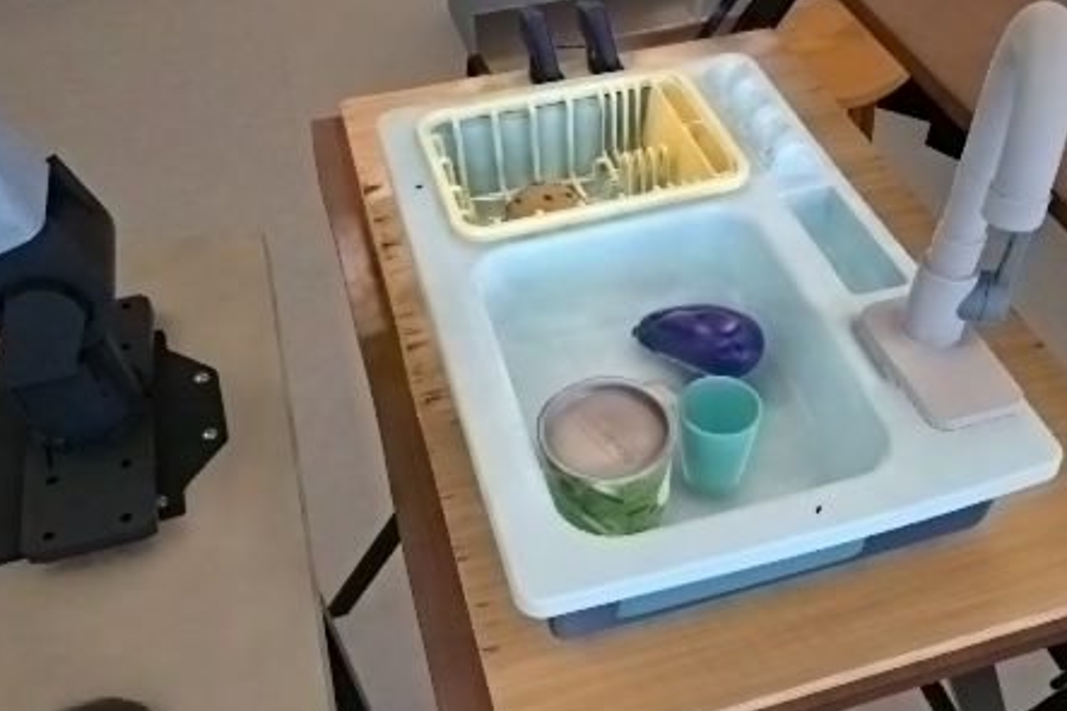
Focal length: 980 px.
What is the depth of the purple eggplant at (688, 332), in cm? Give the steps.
True size ≈ 7.2 cm
Opposite edges: (643, 317), (763, 357)
Apparent size = √((763 − 643)² + (357 − 317)²) = 126 px
Depth = focal length × true size / apparent size = 980 × 7.2 / 126 = 56.0 cm
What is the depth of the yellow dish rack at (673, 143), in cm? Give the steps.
True size ≈ 18.3 cm
Opposite edges: (433, 181), (722, 123)
Apparent size = √((722 − 433)² + (181 − 123)²) = 295 px
Depth = focal length × true size / apparent size = 980 × 18.3 / 295 = 60.8 cm
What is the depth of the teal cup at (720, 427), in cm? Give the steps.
True size ≈ 6.0 cm
Opposite edges: (720, 376), (720, 493)
Apparent size = 493 − 376 = 117 px
Depth = focal length × true size / apparent size = 980 × 6.0 / 117 = 50.3 cm
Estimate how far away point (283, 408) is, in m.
0.610
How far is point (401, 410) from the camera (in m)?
0.599
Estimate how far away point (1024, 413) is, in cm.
46.6
